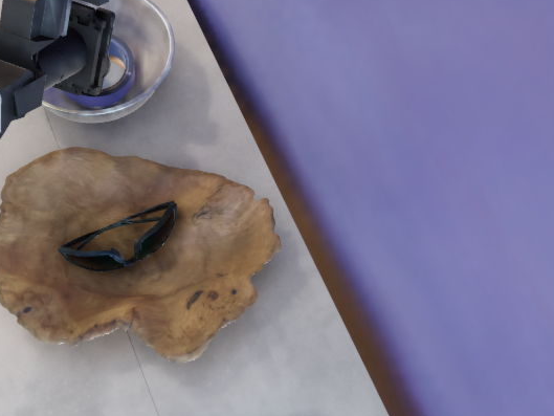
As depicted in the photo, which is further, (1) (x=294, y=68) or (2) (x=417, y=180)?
(1) (x=294, y=68)

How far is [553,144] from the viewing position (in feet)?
2.041

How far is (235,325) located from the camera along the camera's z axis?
3.552 ft

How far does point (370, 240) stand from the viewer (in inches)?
40.06

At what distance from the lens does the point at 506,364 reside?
2.657 feet

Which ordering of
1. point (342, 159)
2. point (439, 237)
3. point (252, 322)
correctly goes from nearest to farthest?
point (439, 237) < point (342, 159) < point (252, 322)

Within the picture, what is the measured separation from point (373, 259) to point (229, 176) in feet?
0.760

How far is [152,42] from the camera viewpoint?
48.30 inches

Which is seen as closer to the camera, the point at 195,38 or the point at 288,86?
the point at 288,86

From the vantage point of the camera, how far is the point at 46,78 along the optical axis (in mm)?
1022

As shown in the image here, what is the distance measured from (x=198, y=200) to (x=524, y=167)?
50.9 centimetres

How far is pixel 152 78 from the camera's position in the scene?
121.6cm

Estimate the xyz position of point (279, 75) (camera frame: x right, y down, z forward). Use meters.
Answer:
(0.002, -0.148, 1.109)

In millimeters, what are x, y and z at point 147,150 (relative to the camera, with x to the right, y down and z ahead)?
(-156, -69, 1189)

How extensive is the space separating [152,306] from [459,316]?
35.1cm

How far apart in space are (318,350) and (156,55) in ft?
1.380

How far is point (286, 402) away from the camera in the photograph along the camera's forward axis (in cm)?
104.2
